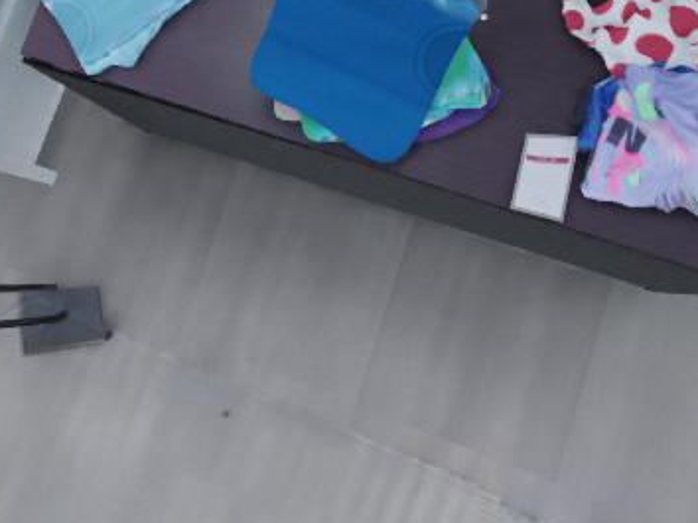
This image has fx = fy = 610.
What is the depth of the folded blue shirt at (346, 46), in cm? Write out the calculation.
True size ≈ 29.0 cm
Endpoints: (268, 21), (443, 79)
Apparent size = √((443 - 268)² + (79 - 21)²) = 184 px
Distance = focal length · true size / apparent size = 610 · 29.0 / 184 = 96.1 cm
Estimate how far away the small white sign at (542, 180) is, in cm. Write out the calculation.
True size ≈ 13.3 cm
Endpoints: (536, 214), (552, 134)
Apparent size = √((552 - 536)² + (214 - 134)²) = 82 px
Distance = focal length · true size / apparent size = 610 · 13.3 / 82 = 98.9 cm
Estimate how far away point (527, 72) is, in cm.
99.5
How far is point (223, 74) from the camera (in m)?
1.091
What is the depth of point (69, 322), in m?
1.710
